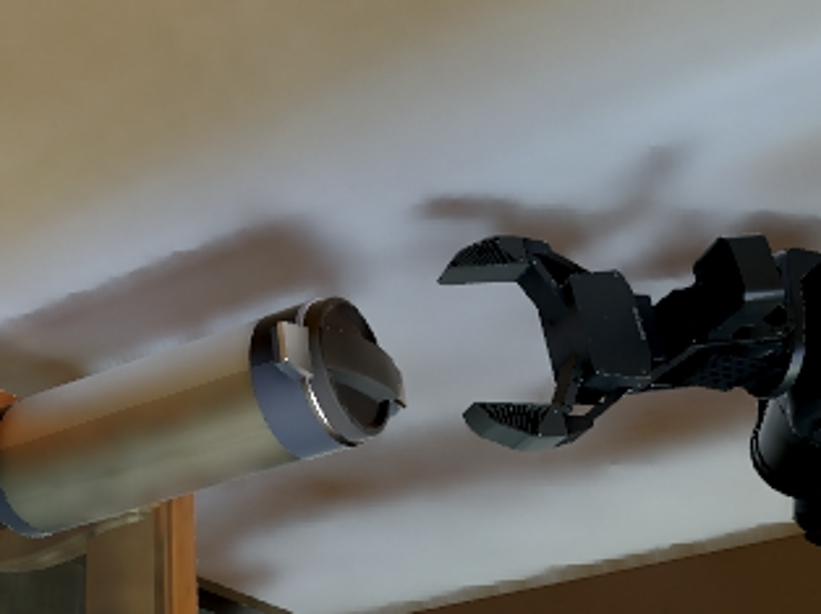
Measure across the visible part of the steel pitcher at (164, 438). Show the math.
Real size ≈ 10.2 cm
Edges: (141, 358), (181, 495)
Size in the image = √((181 - 141)² + (495 - 358)²) = 143 px
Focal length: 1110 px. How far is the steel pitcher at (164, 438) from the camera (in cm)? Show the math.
Distance from the camera = focal length × real size / size in the image = 1110 × 10.2 / 143 = 79.2 cm
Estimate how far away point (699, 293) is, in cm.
72.9
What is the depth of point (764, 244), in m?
0.684
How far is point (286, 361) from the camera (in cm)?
69.0
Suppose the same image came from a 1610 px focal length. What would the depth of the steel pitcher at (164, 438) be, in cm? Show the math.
Distance from the camera = focal length × real size / size in the image = 1610 × 10.2 / 143 = 114.8 cm
